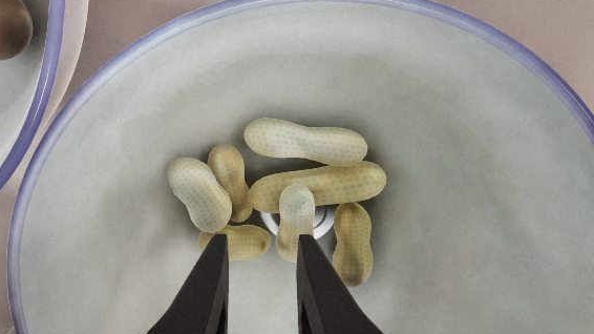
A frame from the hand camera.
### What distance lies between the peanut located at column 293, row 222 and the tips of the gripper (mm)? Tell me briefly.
Roughly 26 mm.

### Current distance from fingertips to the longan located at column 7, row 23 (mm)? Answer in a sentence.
It measures 86 mm.

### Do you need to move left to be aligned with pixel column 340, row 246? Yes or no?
no

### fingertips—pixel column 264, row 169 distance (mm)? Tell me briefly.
My estimate: 48 mm.

